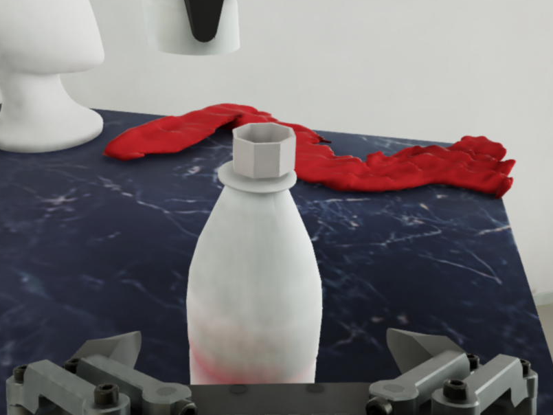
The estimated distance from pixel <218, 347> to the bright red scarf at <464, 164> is 499 millimetres.
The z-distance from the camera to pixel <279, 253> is 216 millimetres.
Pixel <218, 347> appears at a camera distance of 229 millimetres.
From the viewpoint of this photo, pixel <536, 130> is 1312 millimetres away.
